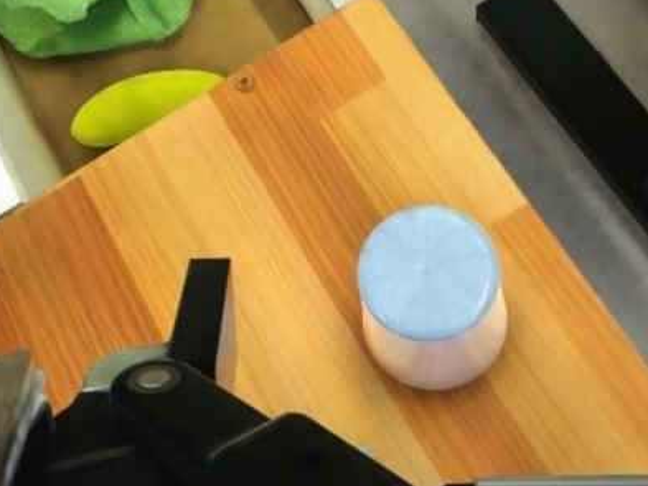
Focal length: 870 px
Q: Depth estimate for the surface at <201, 130>, please. Use a full sentence.
A: From where the picture was taken, the surface at <201, 130> is about 337 millimetres away.
Q: Depth estimate for the light blue cup at <422, 280>, please. Use a full sentence.
A: From where the picture was taken, the light blue cup at <422, 280> is about 238 millimetres away.
Q: Depth estimate for the surface at <414, 173>, please. Use a full sentence.
A: From where the picture was taken, the surface at <414, 173> is about 319 millimetres away.
